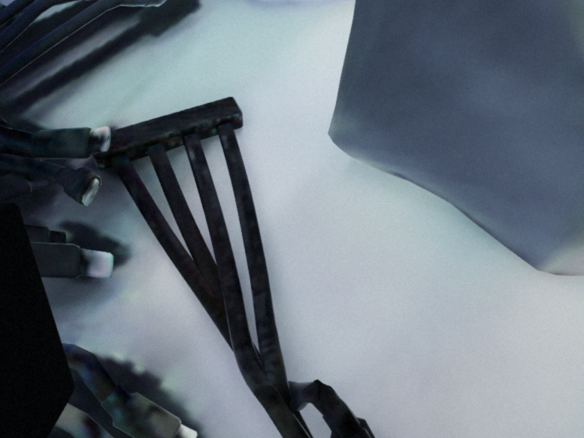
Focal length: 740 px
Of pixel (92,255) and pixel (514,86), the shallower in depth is pixel (514,86).
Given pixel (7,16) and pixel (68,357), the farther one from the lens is pixel (7,16).
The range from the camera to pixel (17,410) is 7 centimeters.
